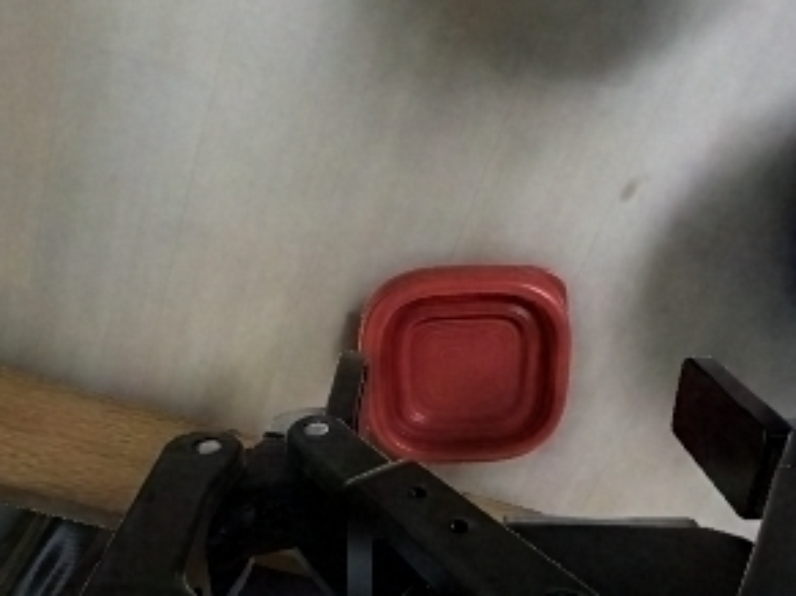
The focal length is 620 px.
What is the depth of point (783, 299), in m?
0.203
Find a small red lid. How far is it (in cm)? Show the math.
Position in the image: (455, 395)
Endpoints: (465, 265), (465, 464)
Span in the image = 464 − 265 = 199 px
Physical span ≈ 6.7 cm
Depth = focal length × physical span ÷ span in the image = 620 × 6.7 ÷ 199 = 20.9 cm
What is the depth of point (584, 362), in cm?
21.0
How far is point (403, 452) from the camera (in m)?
0.207
